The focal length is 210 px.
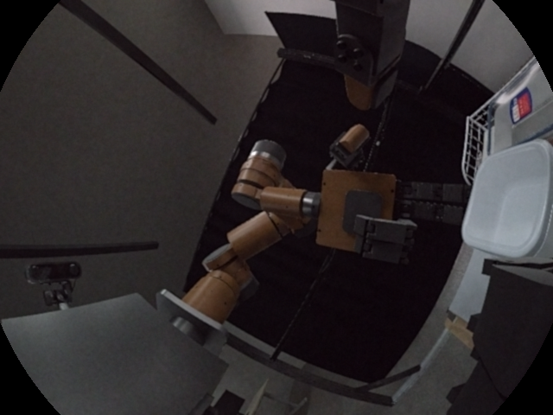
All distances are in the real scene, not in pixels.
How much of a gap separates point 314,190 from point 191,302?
1.125 meters

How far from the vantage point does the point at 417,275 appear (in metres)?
1.192

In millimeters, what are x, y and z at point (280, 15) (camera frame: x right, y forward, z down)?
(26, 957, -1277)

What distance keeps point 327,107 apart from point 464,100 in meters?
1.068

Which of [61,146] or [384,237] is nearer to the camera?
[384,237]

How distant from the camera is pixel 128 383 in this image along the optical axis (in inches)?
6.27

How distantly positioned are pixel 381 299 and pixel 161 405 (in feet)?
4.801

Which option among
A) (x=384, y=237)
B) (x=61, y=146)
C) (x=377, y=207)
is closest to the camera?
(x=384, y=237)

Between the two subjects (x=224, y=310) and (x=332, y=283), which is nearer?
(x=224, y=310)

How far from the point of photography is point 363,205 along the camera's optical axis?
293 millimetres

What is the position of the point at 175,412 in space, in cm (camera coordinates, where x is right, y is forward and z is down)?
(-13.8, 15.6, 28.1)

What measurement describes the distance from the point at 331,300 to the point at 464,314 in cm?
105.7

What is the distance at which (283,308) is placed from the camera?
1403mm

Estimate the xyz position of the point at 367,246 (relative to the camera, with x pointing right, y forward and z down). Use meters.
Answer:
(0.123, 0.257, 0.053)

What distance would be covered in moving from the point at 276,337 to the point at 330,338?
1.370 feet

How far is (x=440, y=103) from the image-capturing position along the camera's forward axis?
3.095ft

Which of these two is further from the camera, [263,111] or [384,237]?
[263,111]

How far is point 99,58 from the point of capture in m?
0.861

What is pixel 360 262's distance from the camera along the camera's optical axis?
1.314m

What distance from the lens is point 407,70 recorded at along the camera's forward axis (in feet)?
3.281

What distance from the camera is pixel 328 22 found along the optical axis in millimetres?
879

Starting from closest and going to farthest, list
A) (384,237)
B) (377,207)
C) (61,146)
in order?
(384,237)
(377,207)
(61,146)

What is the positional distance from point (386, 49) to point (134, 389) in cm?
41.3
